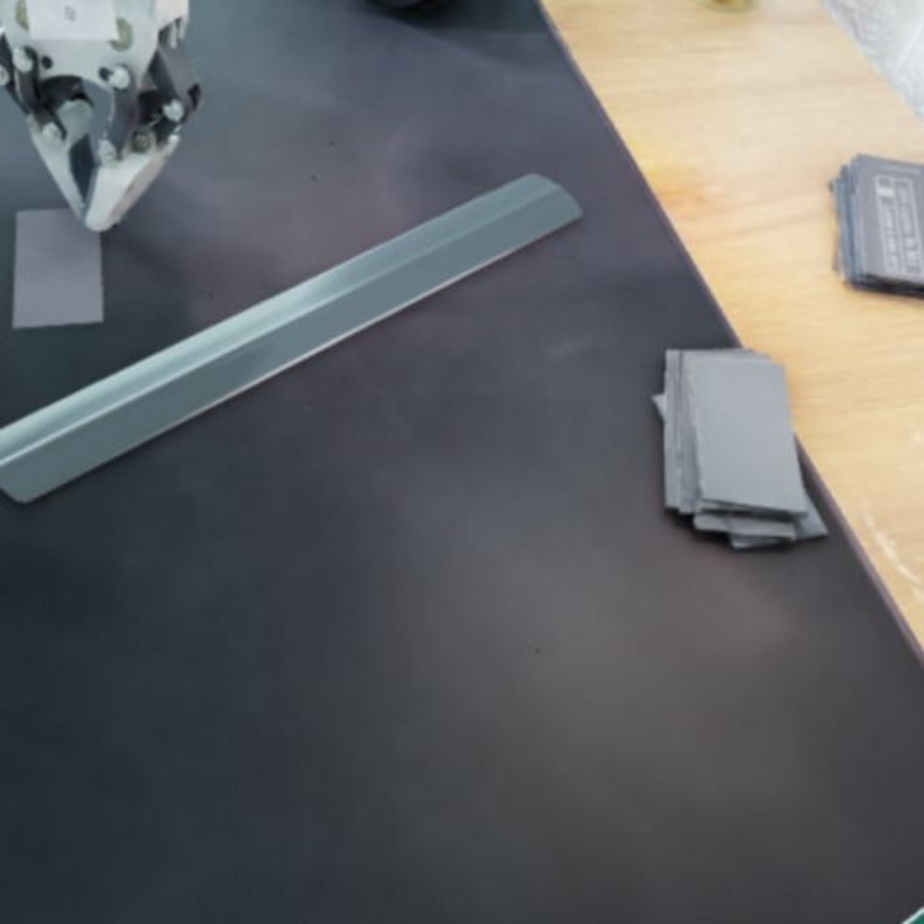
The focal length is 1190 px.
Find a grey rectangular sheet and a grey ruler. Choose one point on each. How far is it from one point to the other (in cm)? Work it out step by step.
Grey rectangular sheet: at (50, 249), depth ~ 54.7 cm
Grey ruler: at (331, 306), depth ~ 53.0 cm
Gap in the image plane ~ 13.3 cm
Depth gap = 54.7 - 53.0 = 1.7 cm
Distance = sqrt(gap in the image plane**2 + depth gap**2) = sqrt(13.3**2 + 1.7**2) = 13.4 cm
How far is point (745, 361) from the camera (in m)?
0.510
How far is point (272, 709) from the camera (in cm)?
41.5
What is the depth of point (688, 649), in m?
0.436
